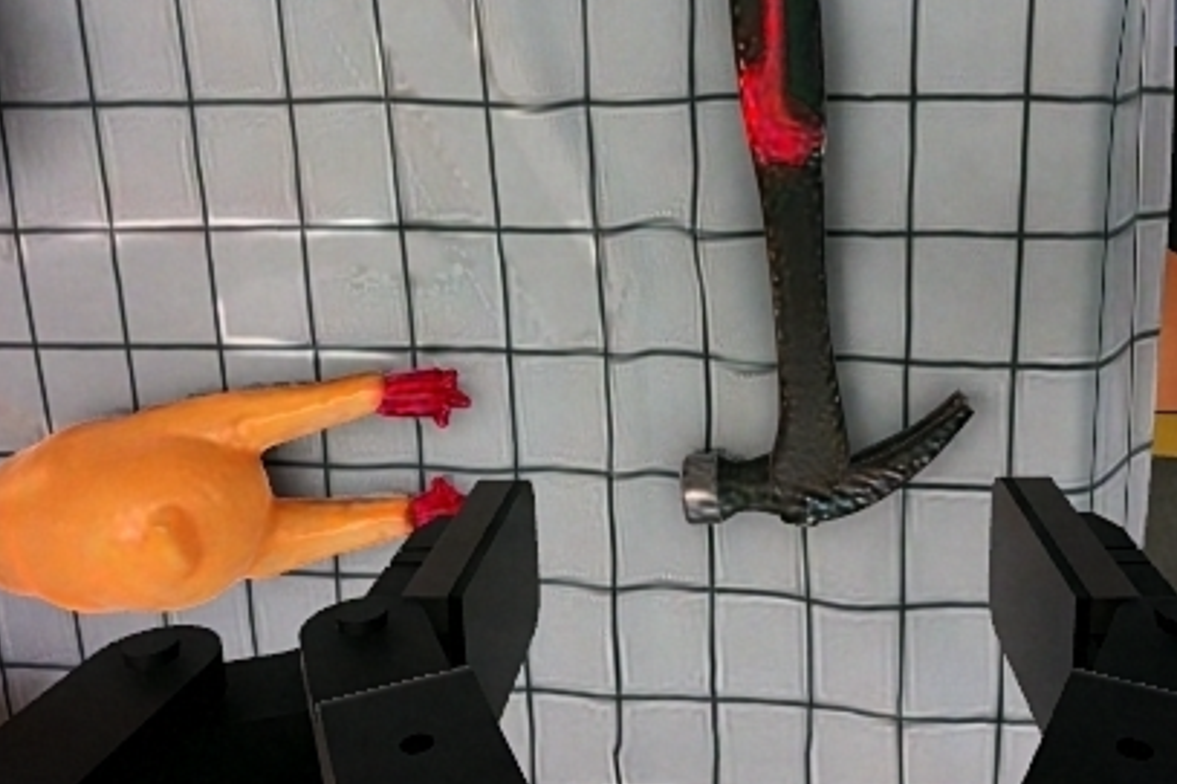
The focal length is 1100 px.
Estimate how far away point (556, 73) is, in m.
0.388
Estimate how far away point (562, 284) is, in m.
0.404
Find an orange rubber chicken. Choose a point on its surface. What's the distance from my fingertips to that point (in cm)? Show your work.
Where the fingertips would meet: pixel (760, 547), depth ~ 15.1 cm
Orange rubber chicken: pixel (160, 493), depth ~ 37.6 cm
Forward = object depth - fingertip depth = 37.6 - 15.1 = 22.5 cm
Right of the fingertips ~ -19.0 cm
Down from the fingertips ~ 3.2 cm
Straight-line distance = sqrt(forward**2 + right**2 + down**2) = sqrt(22.5**2 + (-19.0)**2 + 3.2**2) = 29.6 cm
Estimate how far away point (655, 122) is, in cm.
38.7
